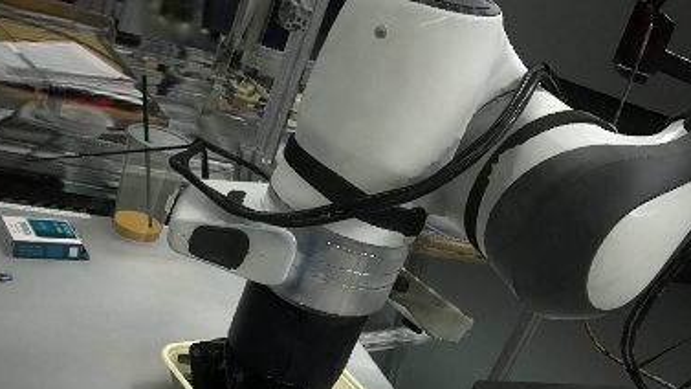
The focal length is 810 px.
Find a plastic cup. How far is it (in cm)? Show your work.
Position in the image: (149, 180)
Endpoints: (117, 193), (173, 203)
Size in pixels = √((173 − 117)² + (203 − 193)²) = 57 px
Physical size ≈ 7.7 cm
Distance from the camera = focal length × physical size ÷ size in pixels = 810 × 7.7 ÷ 57 = 109.4 cm
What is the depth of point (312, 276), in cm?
43.1
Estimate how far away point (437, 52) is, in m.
0.386
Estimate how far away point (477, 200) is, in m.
0.432
